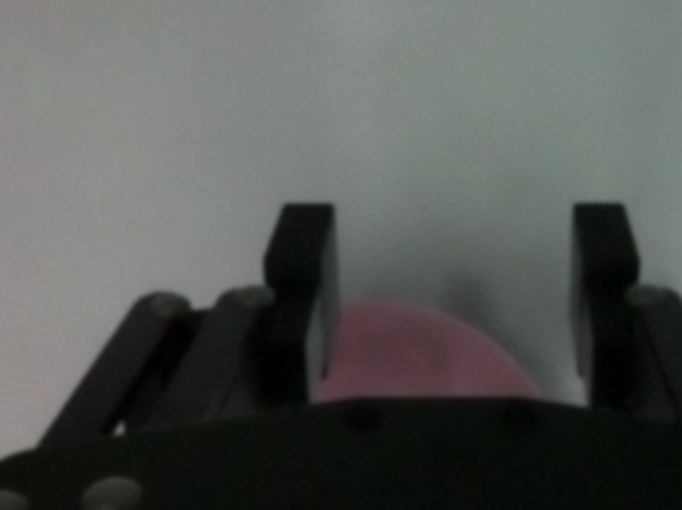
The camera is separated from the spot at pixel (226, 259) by 28.5 cm.
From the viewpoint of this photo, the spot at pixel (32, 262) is 28.4 cm away.
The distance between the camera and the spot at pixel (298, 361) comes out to 15.6 cm.
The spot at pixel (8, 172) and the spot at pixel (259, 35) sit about 6.2 cm from each other.
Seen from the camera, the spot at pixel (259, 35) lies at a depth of 28.3 cm.
